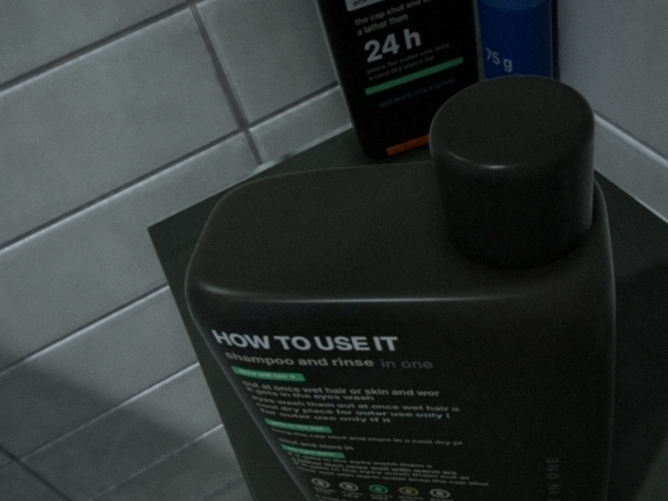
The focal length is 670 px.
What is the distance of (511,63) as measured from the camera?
0.972 feet

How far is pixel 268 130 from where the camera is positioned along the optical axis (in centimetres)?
37.7

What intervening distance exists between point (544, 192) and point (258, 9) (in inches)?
10.63

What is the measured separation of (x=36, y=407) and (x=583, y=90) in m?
0.366

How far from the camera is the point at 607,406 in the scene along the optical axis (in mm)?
130

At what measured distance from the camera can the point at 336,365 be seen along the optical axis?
12.7cm

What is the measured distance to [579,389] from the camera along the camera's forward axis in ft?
0.399

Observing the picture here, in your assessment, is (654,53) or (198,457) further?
(198,457)

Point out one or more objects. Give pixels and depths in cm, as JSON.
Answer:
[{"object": "dark bottle", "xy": [408, 448], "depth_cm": 14.7}]

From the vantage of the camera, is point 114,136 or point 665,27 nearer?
point 665,27

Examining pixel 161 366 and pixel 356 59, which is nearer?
pixel 356 59

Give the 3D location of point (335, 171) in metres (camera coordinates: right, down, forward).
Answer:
(0.000, -0.017, 0.140)

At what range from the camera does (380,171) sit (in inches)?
5.35

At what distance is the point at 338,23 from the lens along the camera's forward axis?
0.304m

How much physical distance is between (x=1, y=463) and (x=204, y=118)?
268 millimetres

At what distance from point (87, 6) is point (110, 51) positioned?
22 millimetres

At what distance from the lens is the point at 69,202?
353 millimetres

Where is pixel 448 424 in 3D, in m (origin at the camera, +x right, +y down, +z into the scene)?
(0.024, 0.036, 0.136)
